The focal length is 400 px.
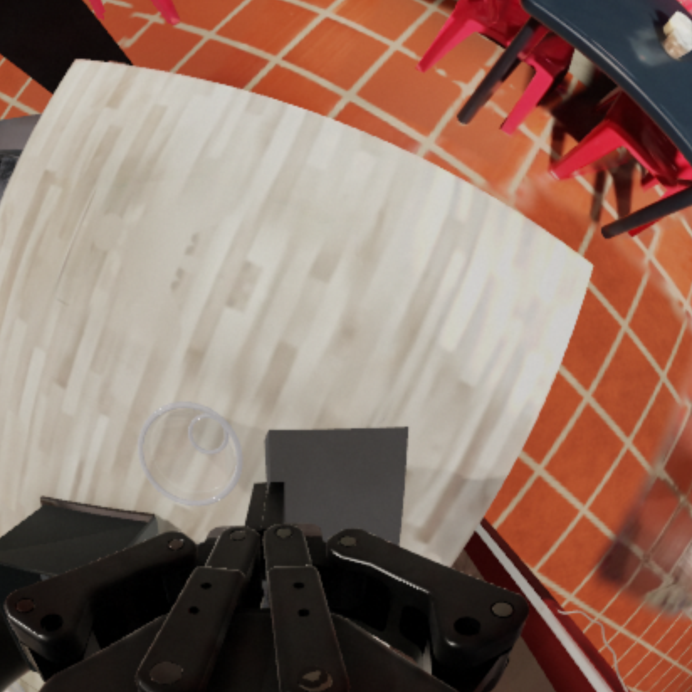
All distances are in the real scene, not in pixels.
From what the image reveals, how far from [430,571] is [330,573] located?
2.9 cm

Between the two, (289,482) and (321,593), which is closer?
(321,593)

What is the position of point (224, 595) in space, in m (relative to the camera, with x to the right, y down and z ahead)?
(-0.025, 0.053, 0.070)

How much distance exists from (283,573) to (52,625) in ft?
0.19

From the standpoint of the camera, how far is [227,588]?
0.239 ft

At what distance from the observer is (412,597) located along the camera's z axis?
83 mm

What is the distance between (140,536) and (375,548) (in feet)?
0.51

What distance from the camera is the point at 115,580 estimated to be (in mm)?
75

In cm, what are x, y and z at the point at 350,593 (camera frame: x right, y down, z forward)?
(0.3, 7.0, 9.8)

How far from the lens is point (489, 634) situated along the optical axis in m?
0.06

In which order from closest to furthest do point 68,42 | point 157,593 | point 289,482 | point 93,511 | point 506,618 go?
1. point 506,618
2. point 157,593
3. point 289,482
4. point 93,511
5. point 68,42

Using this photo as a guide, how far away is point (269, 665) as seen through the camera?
0.06 metres

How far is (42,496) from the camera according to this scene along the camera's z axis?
202 millimetres

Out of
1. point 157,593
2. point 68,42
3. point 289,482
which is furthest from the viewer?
point 68,42

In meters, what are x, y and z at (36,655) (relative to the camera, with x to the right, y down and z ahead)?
(-0.067, 0.070, 0.049)

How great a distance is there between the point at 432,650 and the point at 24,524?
245 mm

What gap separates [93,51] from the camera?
0.41 meters

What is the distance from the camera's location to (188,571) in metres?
0.09

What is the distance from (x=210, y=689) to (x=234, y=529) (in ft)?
0.18

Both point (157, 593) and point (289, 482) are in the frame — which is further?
point (289, 482)

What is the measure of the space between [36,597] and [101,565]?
0.82 inches

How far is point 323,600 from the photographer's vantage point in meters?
0.07

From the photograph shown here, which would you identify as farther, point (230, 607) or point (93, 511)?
point (93, 511)
